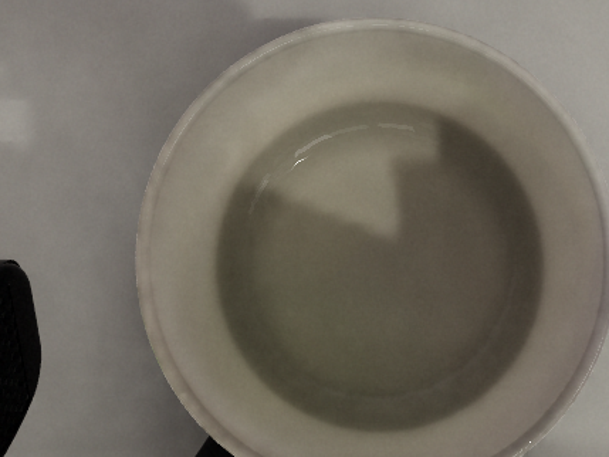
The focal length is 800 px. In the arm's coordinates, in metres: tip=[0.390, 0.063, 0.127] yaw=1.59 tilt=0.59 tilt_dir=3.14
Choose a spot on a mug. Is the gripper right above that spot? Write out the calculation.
Mug: pixel (331, 253)
Where the gripper would land: (380, 308)
Gap right in the image ≈ -0.014 m
Gap up in the image ≈ 0.014 m
Image right, in the arm's axes = (cos(yaw), sin(yaw)) = (cos(1.59), sin(1.59)) = (-0.019, 1.000)
Image up, in the arm's axes = (-sin(yaw), cos(yaw)) = (-1.000, -0.019)
Move = gap right × image right + gap up × image up = -0.014 × (-0.019, 1.000) + 0.014 × (-1.000, -0.019) = (-0.014, -0.014) m
New position = tip + move = (0.390, 0.063) + (-0.014, -0.014) = (0.376, 0.049) m
Distance to move = √((-0.014)² + (-0.014)²) = 0.01980 m
Lined up (within 0.02 m)? 0.01980 < 0.02, so yes
